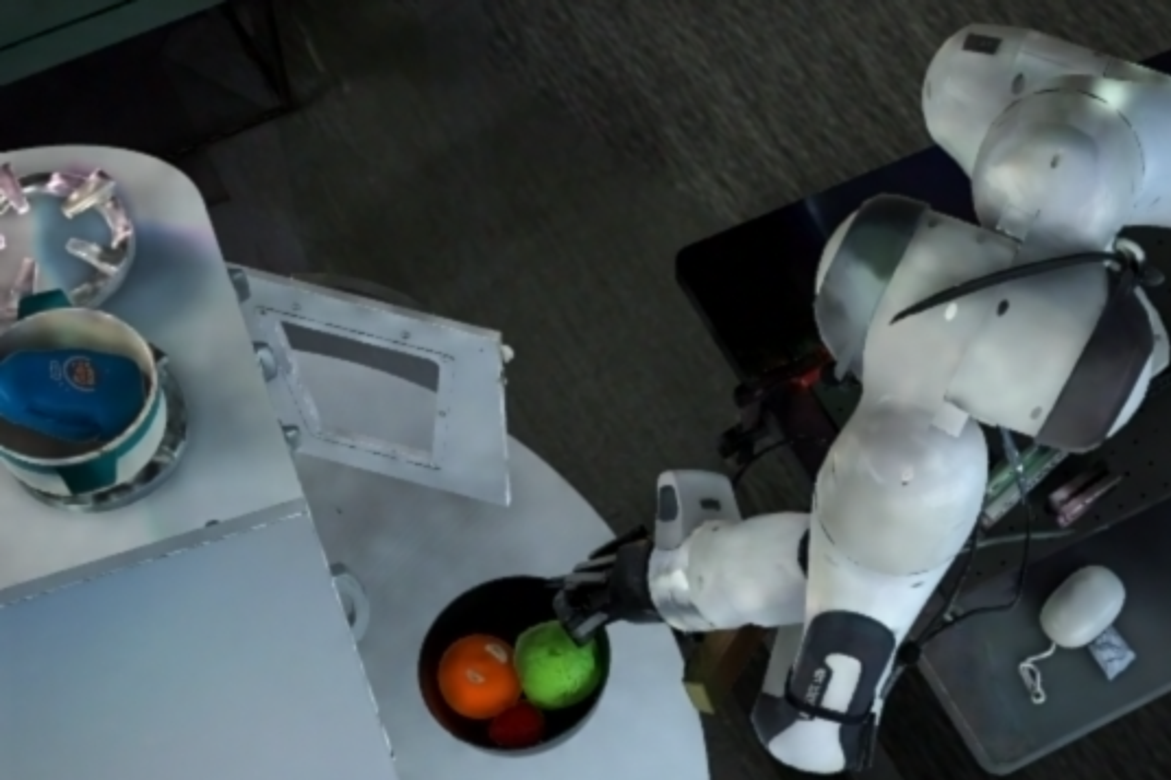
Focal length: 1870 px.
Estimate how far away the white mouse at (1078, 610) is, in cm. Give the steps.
Actual span: about 12.6 cm
Edge pixels: (1022, 676), (1112, 572)
Apparent span = sqrt((1112 - 1022)^2 + (676 - 572)^2) = 138 px
Depth = focal length * actual span / apparent span = 1870 * 12.6 / 138 = 170.7 cm
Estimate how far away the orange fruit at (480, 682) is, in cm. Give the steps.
Actual span: about 7.2 cm
Edge pixels: (480, 636), (480, 718)
Apparent span = 718 - 636 = 82 px
Depth = focal length * actual span / apparent span = 1870 * 7.2 / 82 = 164.2 cm
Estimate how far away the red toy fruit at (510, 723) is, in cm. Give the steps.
Actual span: about 4.6 cm
Edge pixels: (492, 723), (545, 723)
Apparent span = 545 - 492 = 53 px
Depth = focal length * actual span / apparent span = 1870 * 4.6 / 53 = 162.3 cm
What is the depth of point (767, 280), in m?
1.820
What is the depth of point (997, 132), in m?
1.203
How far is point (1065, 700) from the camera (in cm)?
162.8
